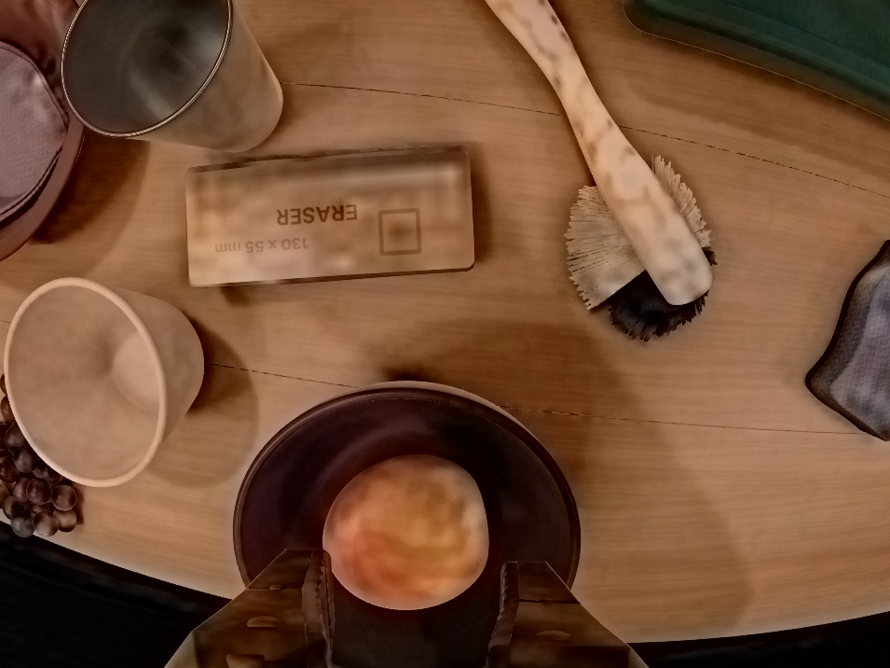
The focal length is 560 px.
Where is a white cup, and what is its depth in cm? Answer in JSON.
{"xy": [87, 378], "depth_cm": 25.8}
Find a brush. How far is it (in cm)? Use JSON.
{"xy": [657, 286], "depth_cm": 23.3}
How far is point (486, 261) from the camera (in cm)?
26.8
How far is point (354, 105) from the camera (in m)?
0.264
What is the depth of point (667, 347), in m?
0.269
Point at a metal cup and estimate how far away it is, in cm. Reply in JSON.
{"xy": [166, 72], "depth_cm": 22.5}
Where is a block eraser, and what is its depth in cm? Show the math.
Position in the image: (413, 189)
Edges: (324, 155), (333, 280)
Span in the image = √((333 − 324)² + (280 − 155)²) = 125 px
True span ≈ 5.5 cm
Distance from the camera = focal length × true span / span in the image = 560 × 5.5 / 125 = 24.6 cm
